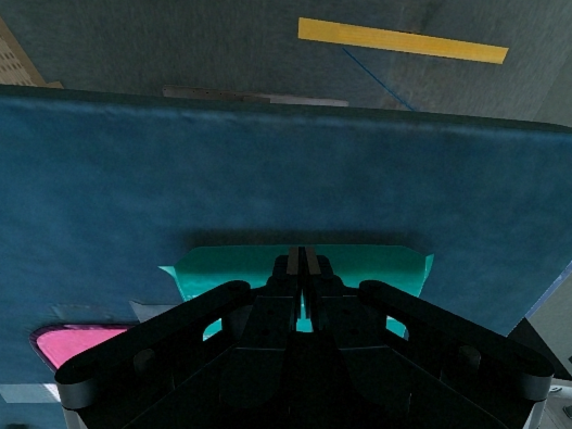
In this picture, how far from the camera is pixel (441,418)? ~5.6cm.
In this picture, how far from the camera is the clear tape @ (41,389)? ~37.4cm.
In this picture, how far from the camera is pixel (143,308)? ~27.7cm.
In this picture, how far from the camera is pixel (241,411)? ~5.1cm.
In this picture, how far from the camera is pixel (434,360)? ~8.4cm.
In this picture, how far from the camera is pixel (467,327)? ~8.2cm.
